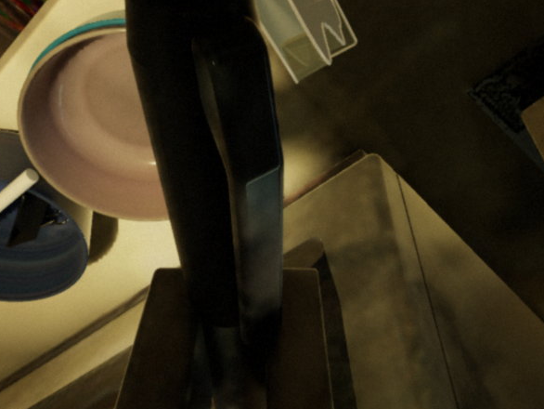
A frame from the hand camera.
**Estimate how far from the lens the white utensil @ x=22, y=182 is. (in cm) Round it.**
32cm

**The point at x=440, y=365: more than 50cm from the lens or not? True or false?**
false

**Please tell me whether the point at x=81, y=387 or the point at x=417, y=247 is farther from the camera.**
the point at x=81, y=387

